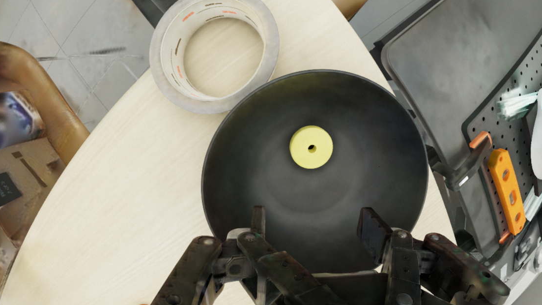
<question>Planning a pinch grasp on the yellow ring at pixel 321,150: how wide is it in centimeters? Return JSON.</question>
<answer>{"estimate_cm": 3.7}</answer>
<question>How far away does the brown chair at pixel 13,60 sit from the point where this was shot in centimeters? Return JSON.</question>
<answer>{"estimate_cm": 37.1}</answer>
<question>What's the distance from my viewpoint to the grey tape roll at pixel 175,84 in centimeters? Return JSON.</question>
<answer>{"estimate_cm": 16.8}</answer>
